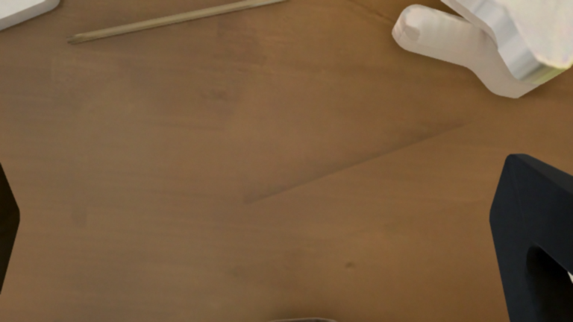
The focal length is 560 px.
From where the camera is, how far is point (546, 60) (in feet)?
0.706

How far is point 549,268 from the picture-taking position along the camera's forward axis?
8.1 cm

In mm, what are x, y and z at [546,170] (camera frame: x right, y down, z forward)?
(36, 1, 78)

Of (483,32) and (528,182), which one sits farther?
(483,32)

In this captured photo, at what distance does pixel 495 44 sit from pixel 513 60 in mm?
12

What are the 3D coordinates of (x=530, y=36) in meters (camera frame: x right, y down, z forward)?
(0.095, -0.049, 0.217)

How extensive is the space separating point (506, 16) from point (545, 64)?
0.024 m

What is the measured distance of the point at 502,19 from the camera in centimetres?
22.1

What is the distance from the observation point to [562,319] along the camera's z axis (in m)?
0.077

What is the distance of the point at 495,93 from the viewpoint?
257mm

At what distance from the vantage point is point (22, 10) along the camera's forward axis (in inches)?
9.97

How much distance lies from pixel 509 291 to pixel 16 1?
248 mm

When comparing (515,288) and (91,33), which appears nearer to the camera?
(515,288)

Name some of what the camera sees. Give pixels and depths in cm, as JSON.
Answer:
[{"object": "wooden skewer", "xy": [180, 16], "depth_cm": 25.9}]

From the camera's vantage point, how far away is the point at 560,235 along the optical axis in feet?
0.233

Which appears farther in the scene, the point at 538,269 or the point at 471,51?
the point at 471,51

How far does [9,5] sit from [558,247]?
256 millimetres

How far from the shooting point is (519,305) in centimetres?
8.3
